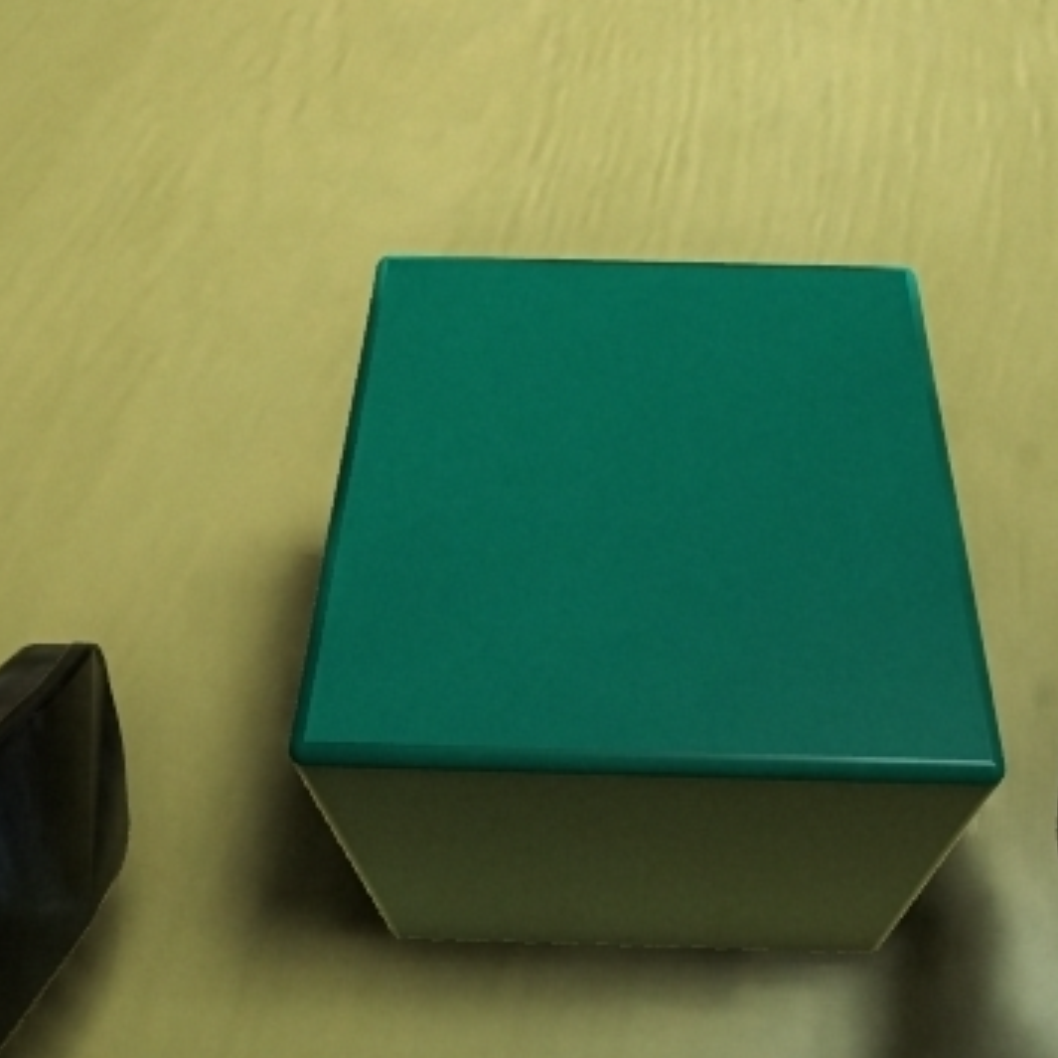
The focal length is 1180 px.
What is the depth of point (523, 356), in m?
0.10
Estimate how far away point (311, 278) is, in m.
0.18
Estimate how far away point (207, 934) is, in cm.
12.4
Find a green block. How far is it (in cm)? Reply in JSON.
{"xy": [686, 698], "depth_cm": 8.4}
